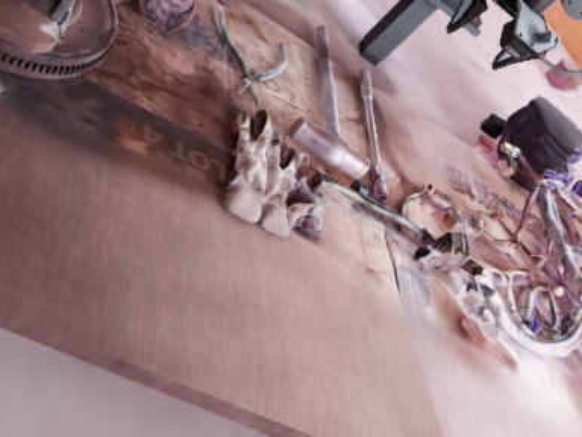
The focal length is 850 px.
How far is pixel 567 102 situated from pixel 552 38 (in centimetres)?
115.4

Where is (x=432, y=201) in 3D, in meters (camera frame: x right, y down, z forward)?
(0.219, -0.027, 1.304)

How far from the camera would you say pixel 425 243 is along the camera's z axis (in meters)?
1.19

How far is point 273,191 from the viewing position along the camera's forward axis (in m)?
1.03

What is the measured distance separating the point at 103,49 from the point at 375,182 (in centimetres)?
46.4

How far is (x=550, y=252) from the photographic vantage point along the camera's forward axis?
136.2 cm

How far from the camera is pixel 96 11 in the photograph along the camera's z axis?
98.0cm

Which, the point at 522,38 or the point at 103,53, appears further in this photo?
the point at 522,38

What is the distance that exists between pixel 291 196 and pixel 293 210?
39mm

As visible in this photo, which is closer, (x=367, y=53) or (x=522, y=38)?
(x=522, y=38)

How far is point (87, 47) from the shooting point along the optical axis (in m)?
0.93

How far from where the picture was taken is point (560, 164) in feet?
5.21

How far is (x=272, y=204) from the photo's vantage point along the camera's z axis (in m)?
1.01

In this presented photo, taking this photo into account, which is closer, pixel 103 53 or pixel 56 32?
pixel 56 32

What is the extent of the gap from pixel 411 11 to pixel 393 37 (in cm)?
5.8

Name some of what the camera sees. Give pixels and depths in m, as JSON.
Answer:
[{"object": "hammer", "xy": [308, 132], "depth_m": 1.149}, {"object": "grey socket extension bar", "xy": [382, 187], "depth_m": 1.210}, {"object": "dirty white work glove", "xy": [279, 217], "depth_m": 1.002}]

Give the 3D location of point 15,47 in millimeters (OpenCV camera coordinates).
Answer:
(-273, -169, 847)

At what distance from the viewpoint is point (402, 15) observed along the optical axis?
4.789 feet
